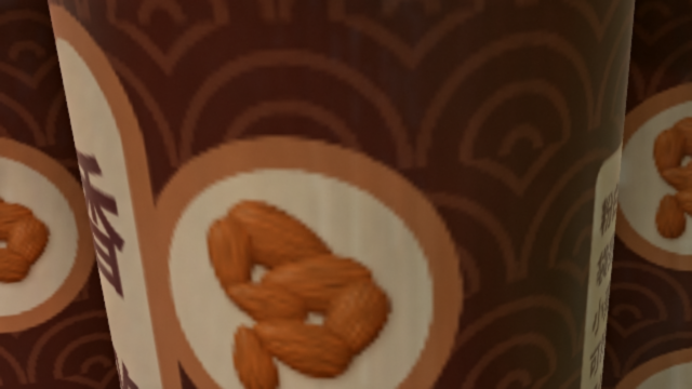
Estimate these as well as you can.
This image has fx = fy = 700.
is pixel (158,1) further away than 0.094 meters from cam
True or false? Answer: False.
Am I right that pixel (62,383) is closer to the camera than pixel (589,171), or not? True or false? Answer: False.
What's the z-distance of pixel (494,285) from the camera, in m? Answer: 0.066 meters.
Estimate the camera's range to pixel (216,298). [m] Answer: 0.066 meters.
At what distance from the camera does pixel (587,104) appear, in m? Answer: 0.066 meters.
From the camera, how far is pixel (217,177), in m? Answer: 0.061 meters.
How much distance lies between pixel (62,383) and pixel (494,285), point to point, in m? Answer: 0.080 meters.
